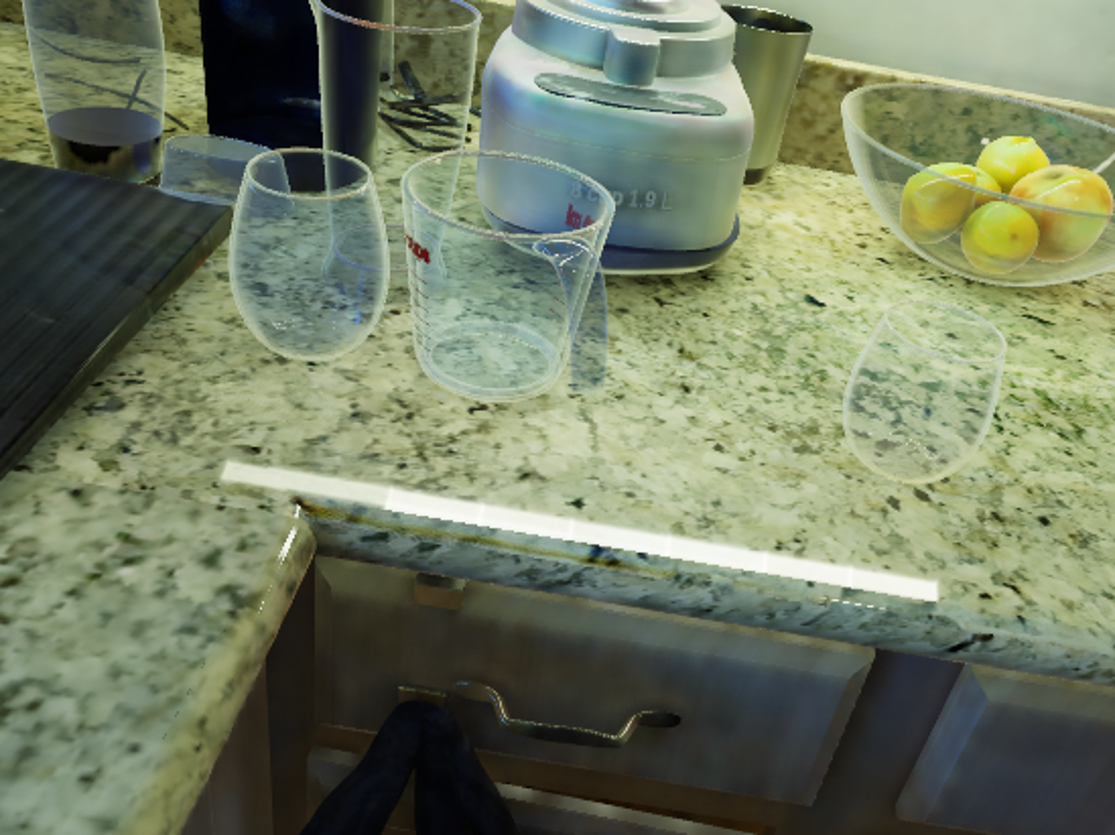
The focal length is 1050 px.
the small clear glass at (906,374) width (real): 79 mm
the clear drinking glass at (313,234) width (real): 86 mm
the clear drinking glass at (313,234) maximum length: 122 mm
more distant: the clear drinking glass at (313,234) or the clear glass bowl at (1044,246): the clear glass bowl
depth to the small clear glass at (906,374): 561 mm
